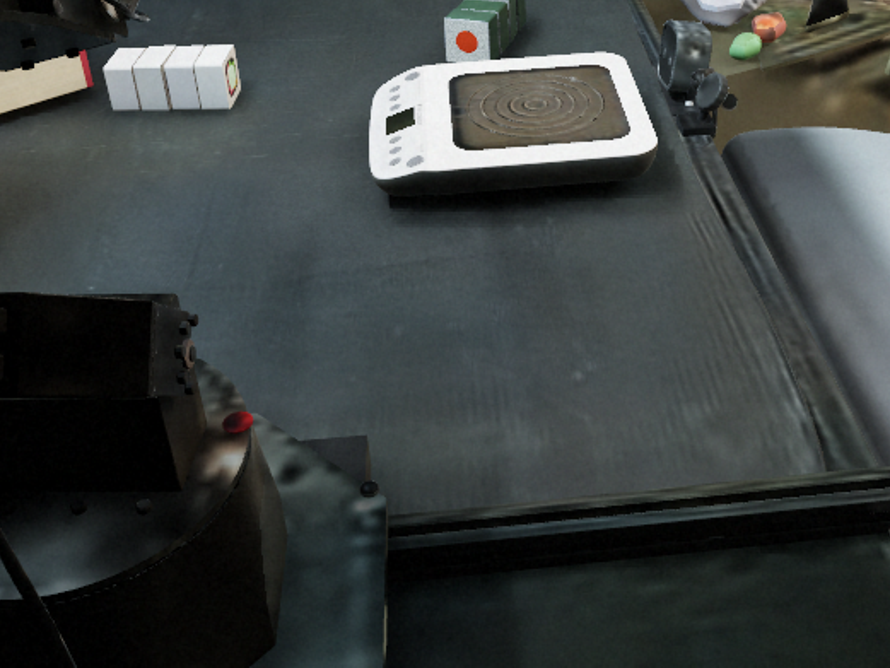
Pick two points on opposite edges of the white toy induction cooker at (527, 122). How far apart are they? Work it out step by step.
Actual span ≈ 18.3 cm
Edge pixels: (369, 135), (647, 113)
Apparent span = √((647 - 369)² + (135 - 113)²) = 279 px
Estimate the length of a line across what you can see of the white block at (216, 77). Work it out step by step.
Actual span ≈ 4.9 cm
Edge pixels: (212, 46), (222, 109)
Apparent span = √((222 - 212)² + (109 - 46)²) = 64 px
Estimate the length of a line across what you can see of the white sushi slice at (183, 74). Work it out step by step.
Actual span ≈ 4.8 cm
Edge pixels: (181, 109), (185, 46)
Apparent span = √((185 - 181)² + (109 - 46)²) = 63 px
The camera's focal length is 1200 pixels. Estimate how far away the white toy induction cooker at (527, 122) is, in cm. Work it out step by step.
Depth = focal length · actual span / apparent span = 1200 · 18.3 / 279 = 78.7 cm
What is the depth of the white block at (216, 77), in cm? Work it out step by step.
Depth = focal length · actual span / apparent span = 1200 · 4.9 / 64 = 91.9 cm
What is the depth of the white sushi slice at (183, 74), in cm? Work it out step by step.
Depth = focal length · actual span / apparent span = 1200 · 4.8 / 63 = 91.4 cm
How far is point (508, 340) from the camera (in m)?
0.634
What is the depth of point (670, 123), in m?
0.836
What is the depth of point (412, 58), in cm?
95.5
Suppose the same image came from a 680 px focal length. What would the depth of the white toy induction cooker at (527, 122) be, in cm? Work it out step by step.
Depth = focal length · actual span / apparent span = 680 · 18.3 / 279 = 44.6 cm
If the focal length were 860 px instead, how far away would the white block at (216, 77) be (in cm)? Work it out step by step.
Depth = focal length · actual span / apparent span = 860 · 4.9 / 64 = 65.8 cm
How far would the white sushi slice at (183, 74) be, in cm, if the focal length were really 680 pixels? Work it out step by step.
Depth = focal length · actual span / apparent span = 680 · 4.8 / 63 = 51.8 cm
